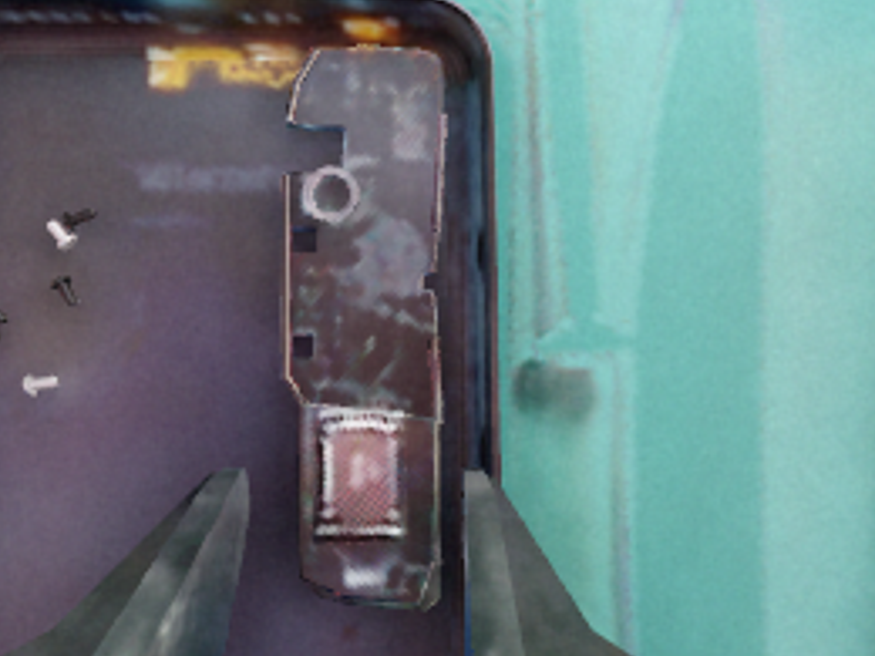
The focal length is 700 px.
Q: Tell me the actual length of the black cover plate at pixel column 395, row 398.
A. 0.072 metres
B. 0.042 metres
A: A
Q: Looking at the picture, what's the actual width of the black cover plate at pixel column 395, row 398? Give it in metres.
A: 0.020 metres
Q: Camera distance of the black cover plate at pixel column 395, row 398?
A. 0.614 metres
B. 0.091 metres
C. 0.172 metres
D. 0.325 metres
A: B
